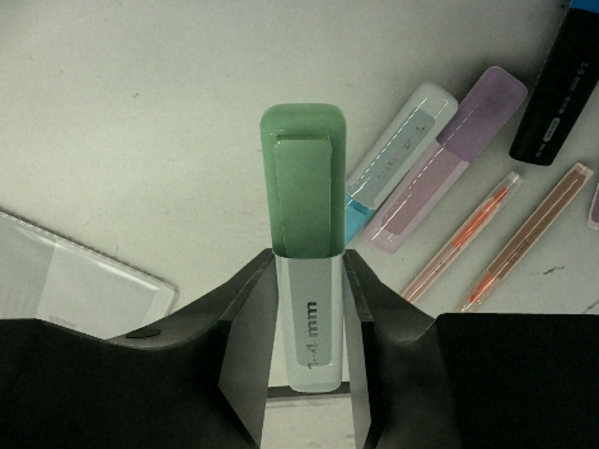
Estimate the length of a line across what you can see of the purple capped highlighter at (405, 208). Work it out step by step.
Physical size: about 7.0 cm
Edges: (375, 247), (451, 152)
Apparent size = sqrt((451 - 375)^2 + (247 - 152)^2) = 122 px
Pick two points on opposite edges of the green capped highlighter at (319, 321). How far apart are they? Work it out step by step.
Physical size: about 2.2 cm
Edges: (281, 324), (343, 320)
Apparent size = sqrt((343 - 281)^2 + (324 - 320)^2) = 62 px
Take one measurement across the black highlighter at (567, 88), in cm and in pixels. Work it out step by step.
Physical size: about 2.6 cm
Edges: (539, 74), (588, 98)
Apparent size = sqrt((588 - 539)^2 + (98 - 74)^2) = 55 px
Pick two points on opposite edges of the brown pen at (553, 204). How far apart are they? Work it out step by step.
Physical size: about 8.2 cm
Edges: (493, 276), (586, 166)
Apparent size = sqrt((586 - 493)^2 + (276 - 166)^2) = 144 px
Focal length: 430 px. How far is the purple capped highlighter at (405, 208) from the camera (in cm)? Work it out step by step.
Depth = focal length * physical size / apparent size = 430 * 7.0 / 122 = 24.7 cm
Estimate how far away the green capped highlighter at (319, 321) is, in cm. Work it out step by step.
Depth = focal length * physical size / apparent size = 430 * 2.2 / 62 = 15.3 cm
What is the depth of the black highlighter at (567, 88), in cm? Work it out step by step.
Depth = focal length * physical size / apparent size = 430 * 2.6 / 55 = 20.3 cm
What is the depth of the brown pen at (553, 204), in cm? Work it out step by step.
Depth = focal length * physical size / apparent size = 430 * 8.2 / 144 = 24.5 cm
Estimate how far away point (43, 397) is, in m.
0.04
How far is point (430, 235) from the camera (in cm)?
27.1
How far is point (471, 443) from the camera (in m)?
0.03
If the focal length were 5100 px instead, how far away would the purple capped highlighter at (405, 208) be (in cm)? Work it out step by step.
Depth = focal length * physical size / apparent size = 5100 * 7.0 / 122 = 292.6 cm
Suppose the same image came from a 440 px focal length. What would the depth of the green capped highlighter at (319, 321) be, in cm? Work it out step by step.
Depth = focal length * physical size / apparent size = 440 * 2.2 / 62 = 15.6 cm
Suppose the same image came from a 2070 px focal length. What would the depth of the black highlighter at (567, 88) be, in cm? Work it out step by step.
Depth = focal length * physical size / apparent size = 2070 * 2.6 / 55 = 97.9 cm
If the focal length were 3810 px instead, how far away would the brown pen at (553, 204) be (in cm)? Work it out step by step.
Depth = focal length * physical size / apparent size = 3810 * 8.2 / 144 = 217.0 cm
